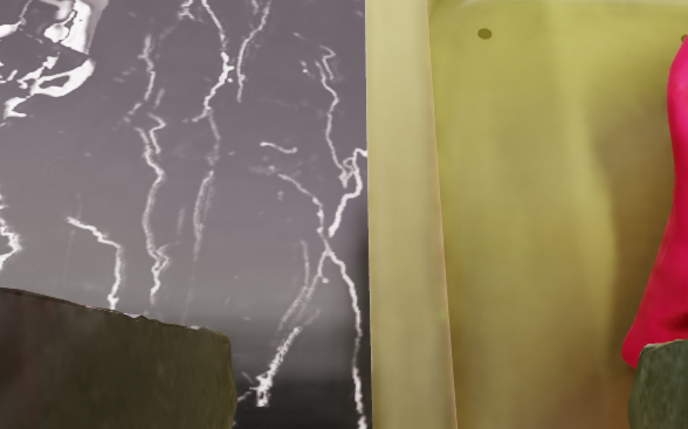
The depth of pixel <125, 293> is 27 cm.
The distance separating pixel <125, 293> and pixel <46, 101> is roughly 9 cm.
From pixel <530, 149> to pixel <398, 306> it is 22 cm.
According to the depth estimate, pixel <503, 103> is 30 cm from the camera.
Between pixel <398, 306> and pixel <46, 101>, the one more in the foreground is pixel <398, 306>.
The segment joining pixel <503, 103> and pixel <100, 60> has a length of 16 cm.
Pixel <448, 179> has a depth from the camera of 28 cm.
